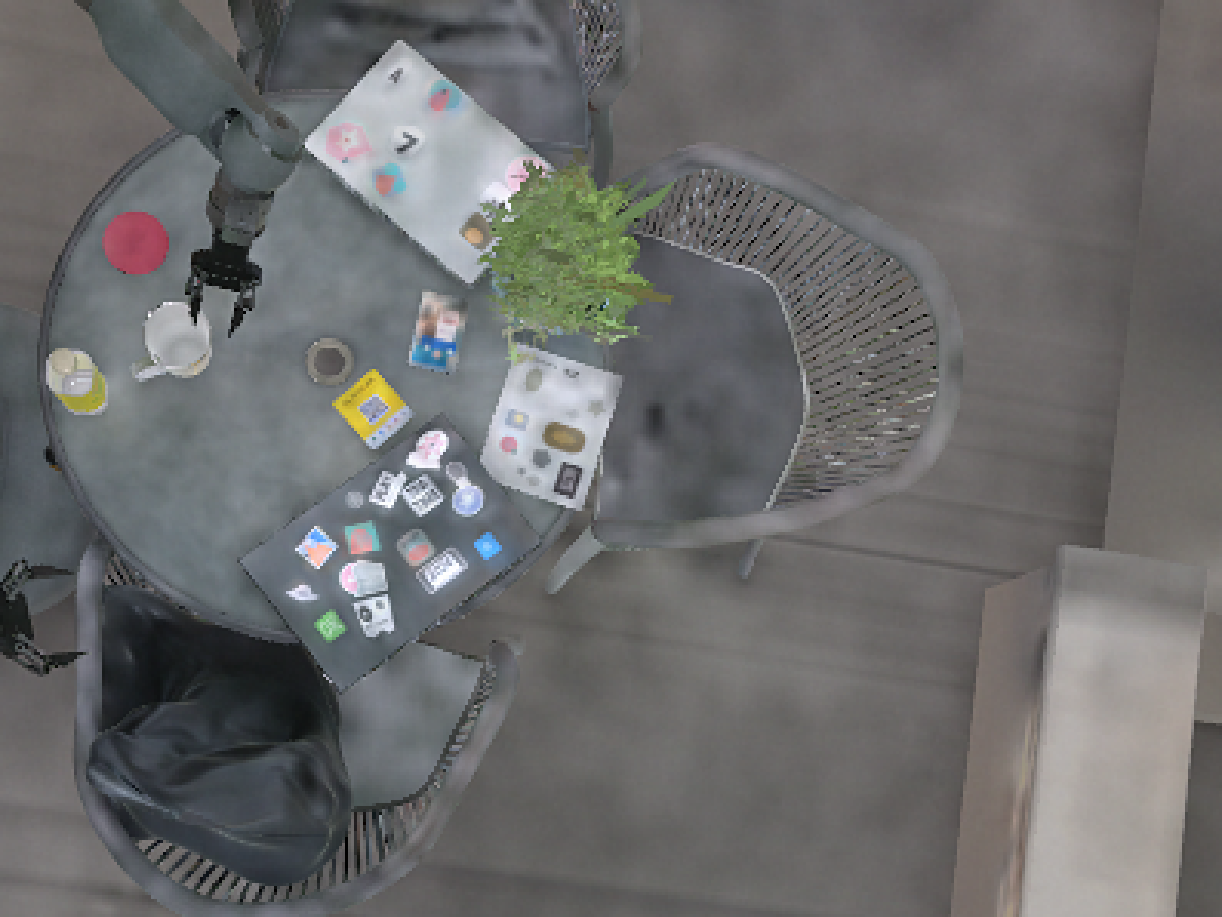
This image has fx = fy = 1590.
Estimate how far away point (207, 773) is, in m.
2.12
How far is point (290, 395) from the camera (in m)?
2.29
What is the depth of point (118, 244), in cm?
227.3
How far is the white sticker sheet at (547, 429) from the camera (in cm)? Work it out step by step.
Physical size ≈ 21.4 cm
Edges: (526, 495), (571, 360)
Size in the image = √((571 − 526)² + (495 − 360)²) = 142 px
Depth = focal length × physical size / size in the image = 1590 × 21.4 / 142 = 239.6 cm
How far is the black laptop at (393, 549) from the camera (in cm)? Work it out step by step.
Physical size ≈ 36.1 cm
Edges: (289, 628), (491, 476)
Size in the image = √((491 − 289)² + (628 − 476)²) = 253 px
Depth = focal length × physical size / size in the image = 1590 × 36.1 / 253 = 226.9 cm
